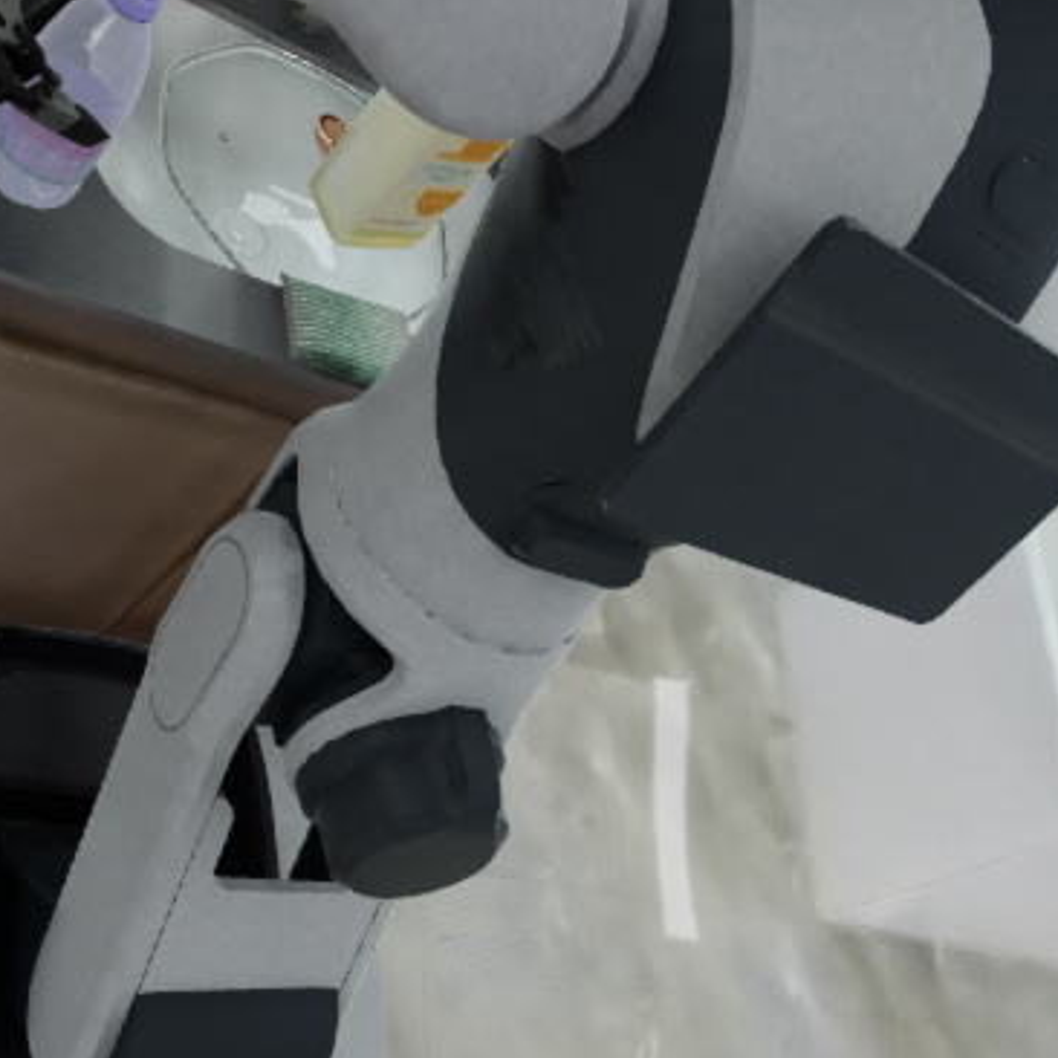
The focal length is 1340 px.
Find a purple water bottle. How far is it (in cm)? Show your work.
Location: (114, 41)
Edge pixels: (66, 96), (132, 19)
Size in pixels = sqrt((132 - 66)**2 + (96 - 19)**2) = 101 px
Real size ~ 6.8 cm
Distance from the camera = focal length * real size / size in pixels = 1340 * 6.8 / 101 = 90.2 cm
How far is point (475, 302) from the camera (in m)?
0.767
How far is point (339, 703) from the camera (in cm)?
89.7
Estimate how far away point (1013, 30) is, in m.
0.611
